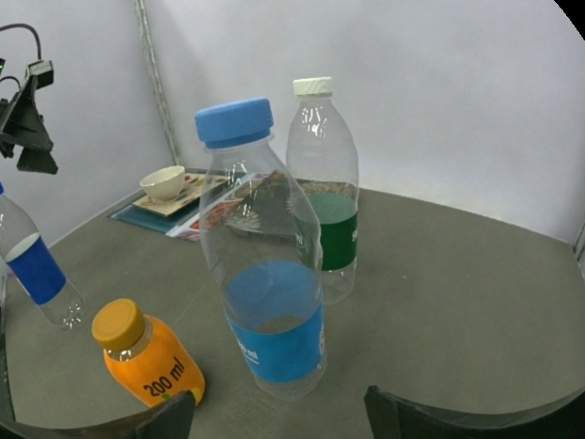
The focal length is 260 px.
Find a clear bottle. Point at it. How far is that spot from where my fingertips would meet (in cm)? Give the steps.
Where the fingertips would meet: pixel (282, 392), depth: about 11.0 cm
Clear bottle: pixel (272, 263), depth: about 10.9 cm
Ahead = object depth - fingertip depth = 10.9 - 11.0 = -0.1 cm
Right of the fingertips: about -0.5 cm
Down from the fingertips: about -6.1 cm
Total distance = sqrt(ahead^2 + right^2 + down^2) = sqrt((-0.1)^2 + (-0.5)^2 + (-6.1)^2) = 6.1 cm
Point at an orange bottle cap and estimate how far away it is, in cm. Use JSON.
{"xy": [127, 319], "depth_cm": 15.0}
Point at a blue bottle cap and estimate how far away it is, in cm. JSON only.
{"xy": [245, 114], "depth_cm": 8.8}
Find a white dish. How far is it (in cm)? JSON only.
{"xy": [157, 186], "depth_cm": 54.9}
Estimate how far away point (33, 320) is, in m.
0.330
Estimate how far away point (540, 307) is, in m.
0.190
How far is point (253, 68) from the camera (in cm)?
53.2
